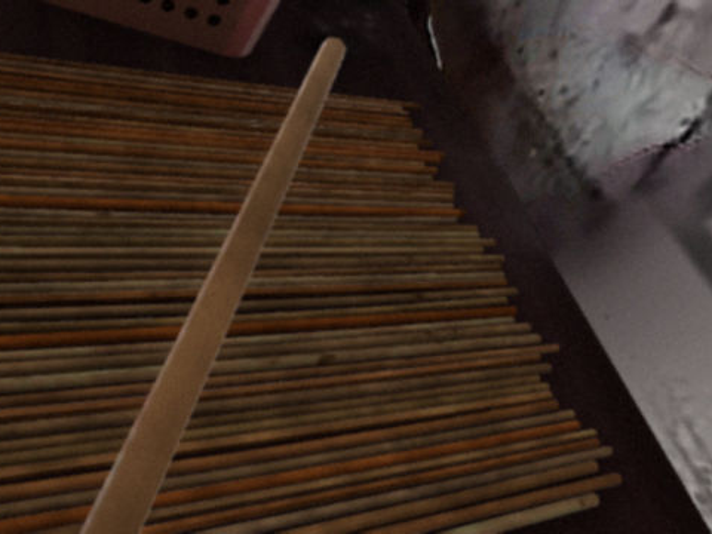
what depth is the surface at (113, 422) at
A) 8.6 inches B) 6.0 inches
B
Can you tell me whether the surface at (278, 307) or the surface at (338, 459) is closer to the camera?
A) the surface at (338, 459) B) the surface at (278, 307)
A
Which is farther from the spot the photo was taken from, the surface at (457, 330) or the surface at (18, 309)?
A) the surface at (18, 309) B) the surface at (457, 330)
B
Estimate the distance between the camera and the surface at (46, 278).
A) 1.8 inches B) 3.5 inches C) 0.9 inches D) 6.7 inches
D
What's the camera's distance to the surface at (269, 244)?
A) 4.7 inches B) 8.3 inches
B
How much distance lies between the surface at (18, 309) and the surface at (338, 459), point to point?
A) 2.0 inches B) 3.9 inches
B
